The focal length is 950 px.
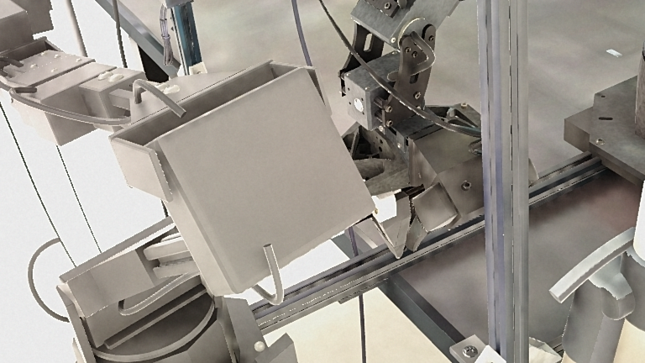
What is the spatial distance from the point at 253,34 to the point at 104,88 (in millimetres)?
742

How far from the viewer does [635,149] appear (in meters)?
0.848

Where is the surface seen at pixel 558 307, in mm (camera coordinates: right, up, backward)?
(187, -100, -758)

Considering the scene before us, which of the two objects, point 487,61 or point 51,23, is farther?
point 51,23

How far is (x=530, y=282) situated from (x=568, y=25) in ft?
1.510

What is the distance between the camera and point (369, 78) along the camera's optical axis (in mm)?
656

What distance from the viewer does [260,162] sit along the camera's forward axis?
1.346 feet

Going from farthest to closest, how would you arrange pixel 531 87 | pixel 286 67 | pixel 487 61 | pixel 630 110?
pixel 531 87 → pixel 630 110 → pixel 487 61 → pixel 286 67

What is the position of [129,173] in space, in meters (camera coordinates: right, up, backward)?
(-0.085, 0.004, -0.420)

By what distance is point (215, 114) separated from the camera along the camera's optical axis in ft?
1.326

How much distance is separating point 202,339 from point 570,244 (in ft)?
1.125

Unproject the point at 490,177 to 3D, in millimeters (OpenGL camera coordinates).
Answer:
(102, 2, -579)

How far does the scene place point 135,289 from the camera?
0.589 meters

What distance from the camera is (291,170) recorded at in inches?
16.39

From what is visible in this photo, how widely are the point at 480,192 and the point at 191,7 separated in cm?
56.9

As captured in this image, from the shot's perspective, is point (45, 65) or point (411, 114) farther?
point (411, 114)

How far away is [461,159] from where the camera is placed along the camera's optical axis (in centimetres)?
62.2

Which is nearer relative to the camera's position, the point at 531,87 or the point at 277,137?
the point at 277,137

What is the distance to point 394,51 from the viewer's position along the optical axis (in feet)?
2.226

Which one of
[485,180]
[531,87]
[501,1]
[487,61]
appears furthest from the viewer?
[531,87]

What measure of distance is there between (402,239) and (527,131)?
214mm

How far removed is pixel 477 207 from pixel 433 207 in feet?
0.091

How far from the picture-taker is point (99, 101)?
0.504 metres
